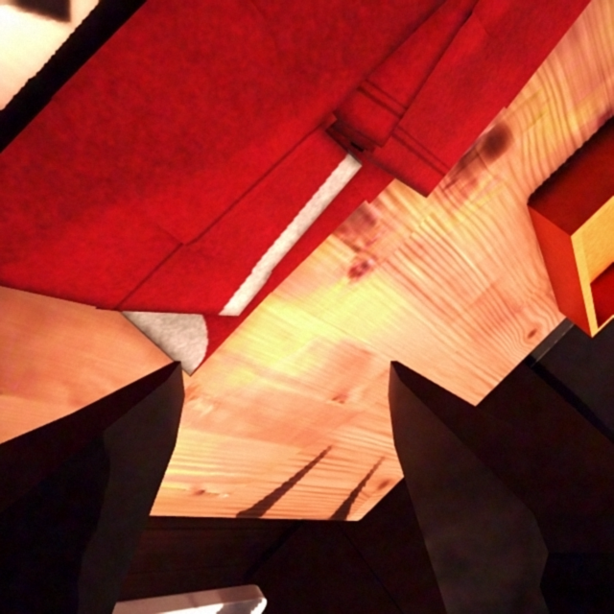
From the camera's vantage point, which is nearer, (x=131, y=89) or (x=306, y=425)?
(x=131, y=89)

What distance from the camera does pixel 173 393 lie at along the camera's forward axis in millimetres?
145

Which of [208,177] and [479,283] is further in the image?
[479,283]

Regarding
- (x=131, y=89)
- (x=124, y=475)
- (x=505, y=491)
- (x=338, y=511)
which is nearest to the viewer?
(x=505, y=491)

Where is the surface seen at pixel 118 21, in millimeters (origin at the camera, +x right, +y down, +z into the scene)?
(-58, -88, 203)

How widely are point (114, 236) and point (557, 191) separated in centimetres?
31.3

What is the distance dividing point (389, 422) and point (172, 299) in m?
0.317

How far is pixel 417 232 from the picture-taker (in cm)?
39.2

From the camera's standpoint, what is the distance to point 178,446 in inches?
15.42

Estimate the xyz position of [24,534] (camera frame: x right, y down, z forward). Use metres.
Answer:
(-0.038, 0.030, 0.087)

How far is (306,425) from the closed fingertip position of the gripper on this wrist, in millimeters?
322

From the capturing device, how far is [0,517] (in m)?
0.082

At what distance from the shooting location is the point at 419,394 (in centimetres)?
12.9

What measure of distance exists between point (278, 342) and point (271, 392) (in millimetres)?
47

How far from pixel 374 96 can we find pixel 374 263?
13.6 cm

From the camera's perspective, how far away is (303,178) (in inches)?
10.93

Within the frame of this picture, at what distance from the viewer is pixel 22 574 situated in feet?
0.288

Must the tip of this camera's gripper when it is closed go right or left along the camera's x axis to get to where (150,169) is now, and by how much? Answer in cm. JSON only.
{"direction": "left", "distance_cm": 5.0}

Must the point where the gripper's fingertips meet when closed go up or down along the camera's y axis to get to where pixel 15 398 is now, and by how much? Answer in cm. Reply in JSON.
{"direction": "down", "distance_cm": 2.5}

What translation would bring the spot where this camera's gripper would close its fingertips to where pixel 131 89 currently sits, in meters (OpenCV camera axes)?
(-0.051, -0.085, 0.054)

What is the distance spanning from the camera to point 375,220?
14.14 inches

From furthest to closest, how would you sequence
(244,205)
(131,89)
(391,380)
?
(244,205)
(131,89)
(391,380)

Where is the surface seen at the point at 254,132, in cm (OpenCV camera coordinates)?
(-1.9, -6.4, 24.3)

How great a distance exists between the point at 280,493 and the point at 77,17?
402 millimetres

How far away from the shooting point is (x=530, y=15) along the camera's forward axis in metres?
0.295

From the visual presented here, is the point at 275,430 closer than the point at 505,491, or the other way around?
the point at 505,491

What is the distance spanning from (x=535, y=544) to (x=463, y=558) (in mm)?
30
